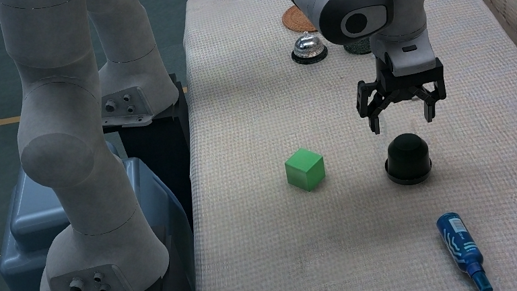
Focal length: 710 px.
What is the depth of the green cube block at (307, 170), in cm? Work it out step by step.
True span ≈ 8.0 cm
Edges: (285, 161), (324, 177)
Span in the image = √((324 - 285)² + (177 - 161)²) = 42 px
Distance from the camera = focal length × true span / span in the image = 710 × 8.0 / 42 = 135.2 cm
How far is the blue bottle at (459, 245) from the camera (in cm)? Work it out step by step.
True span ≈ 4.0 cm
Edges: (450, 252), (473, 238)
Span in the image = √((473 - 450)² + (252 - 238)²) = 27 px
Distance from the camera = focal length × true span / span in the image = 710 × 4.0 / 27 = 105.2 cm
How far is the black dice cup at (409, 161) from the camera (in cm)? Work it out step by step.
True span ≈ 8.2 cm
Edges: (409, 133), (409, 179)
Span in the image = 179 - 133 = 46 px
Distance from the camera = focal length × true span / span in the image = 710 × 8.2 / 46 = 126.6 cm
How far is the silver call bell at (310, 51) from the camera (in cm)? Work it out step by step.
True span ≈ 7.7 cm
Edges: (294, 43), (324, 58)
Span in the image = √((324 - 294)² + (58 - 43)²) = 34 px
Distance from the camera = focal length × true span / span in the image = 710 × 7.7 / 34 = 160.8 cm
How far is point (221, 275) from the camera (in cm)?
118.7
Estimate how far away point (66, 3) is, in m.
0.878
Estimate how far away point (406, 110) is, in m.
1.435
